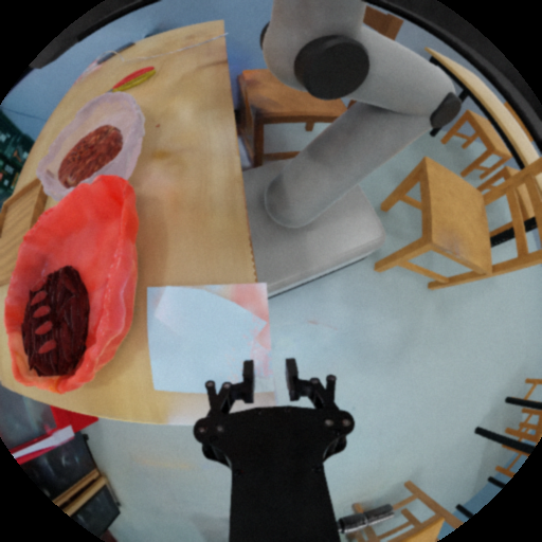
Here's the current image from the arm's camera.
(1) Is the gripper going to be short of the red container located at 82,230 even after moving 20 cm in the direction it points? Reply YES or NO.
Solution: NO
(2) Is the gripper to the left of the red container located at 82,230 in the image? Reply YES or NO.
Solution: NO
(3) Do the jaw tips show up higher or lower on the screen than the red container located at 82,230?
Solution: lower
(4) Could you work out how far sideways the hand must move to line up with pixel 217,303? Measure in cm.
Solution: 4.8 cm to the left
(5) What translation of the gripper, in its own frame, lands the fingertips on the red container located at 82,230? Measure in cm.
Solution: 25.2 cm to the left, 11.6 cm up, 10.0 cm forward
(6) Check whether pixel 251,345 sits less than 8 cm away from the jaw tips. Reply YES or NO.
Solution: YES
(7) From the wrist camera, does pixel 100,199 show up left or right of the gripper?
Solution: left
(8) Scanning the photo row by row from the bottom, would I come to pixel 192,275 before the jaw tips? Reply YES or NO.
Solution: NO
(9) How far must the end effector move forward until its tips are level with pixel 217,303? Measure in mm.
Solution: about 58 mm
